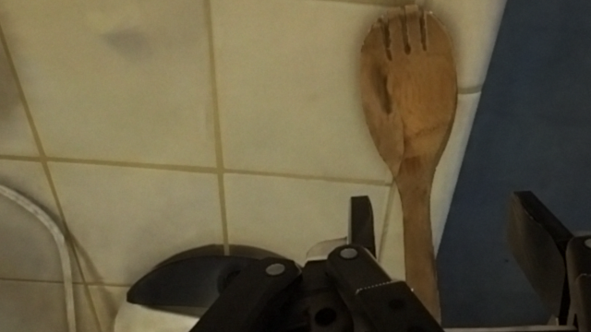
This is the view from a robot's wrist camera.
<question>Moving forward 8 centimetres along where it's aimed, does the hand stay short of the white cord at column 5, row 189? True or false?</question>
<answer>true</answer>
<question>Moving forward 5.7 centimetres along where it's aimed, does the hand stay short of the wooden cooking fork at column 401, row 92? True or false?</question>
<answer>true</answer>
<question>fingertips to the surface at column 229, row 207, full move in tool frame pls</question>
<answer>left 11.2 centimetres / down 6.1 centimetres / forward 14.2 centimetres</answer>
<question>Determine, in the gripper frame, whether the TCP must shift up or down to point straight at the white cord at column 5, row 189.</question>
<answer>down</answer>
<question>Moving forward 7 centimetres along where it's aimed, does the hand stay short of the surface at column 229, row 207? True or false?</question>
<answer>true</answer>
